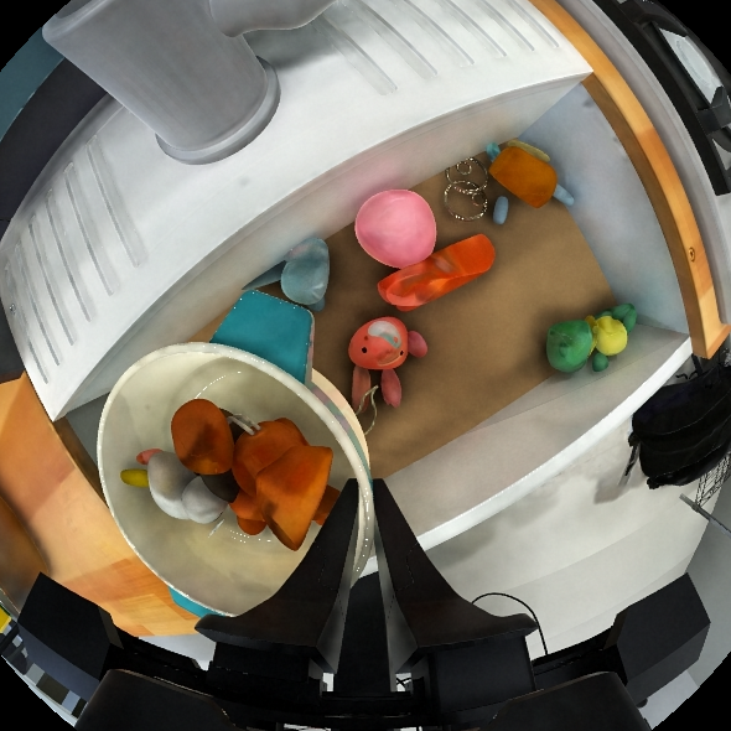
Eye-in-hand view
Order the backpack at (672,418) and the orange plush toy at (281,459) by distance to the camera: which is closest? -> The orange plush toy sits closer.
Estimate, in the real 3D scene, the distance from the pink round toy at (403,240) to the backpack at (672,418). Report lengths in centimetres. -> It comes to 99.3 centimeters.
Tell me whether the surface at (336,327) is closer to the camera than the pink round toy at (403,240). -> nope
what depth is the surface at (160,242) at
Report lengths in centimetres. -> Estimated at 9.5 centimeters.
